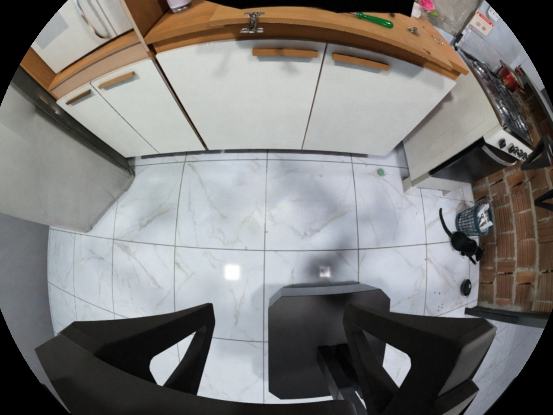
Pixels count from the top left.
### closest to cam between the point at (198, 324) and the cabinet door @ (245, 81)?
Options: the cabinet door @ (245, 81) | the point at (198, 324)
the point at (198, 324)

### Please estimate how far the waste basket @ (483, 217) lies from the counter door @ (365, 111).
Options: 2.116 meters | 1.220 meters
1.220 meters

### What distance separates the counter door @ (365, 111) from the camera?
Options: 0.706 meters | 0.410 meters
0.706 meters

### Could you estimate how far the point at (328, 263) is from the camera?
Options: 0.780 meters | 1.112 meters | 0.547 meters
1.112 meters

